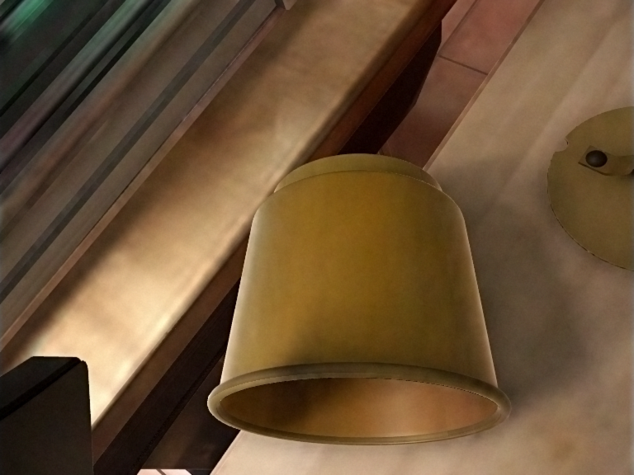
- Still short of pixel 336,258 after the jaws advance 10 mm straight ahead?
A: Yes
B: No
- A
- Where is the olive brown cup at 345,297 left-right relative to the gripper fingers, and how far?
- Left 4 mm.
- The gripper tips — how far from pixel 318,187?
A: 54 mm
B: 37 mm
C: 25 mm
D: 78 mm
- A
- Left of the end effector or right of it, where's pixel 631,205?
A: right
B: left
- A
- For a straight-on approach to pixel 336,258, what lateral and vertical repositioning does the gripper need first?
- Left 6 mm, then up 18 mm.
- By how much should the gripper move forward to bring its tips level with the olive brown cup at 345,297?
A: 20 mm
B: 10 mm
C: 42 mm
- A
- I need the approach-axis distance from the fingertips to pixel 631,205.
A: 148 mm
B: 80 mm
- B
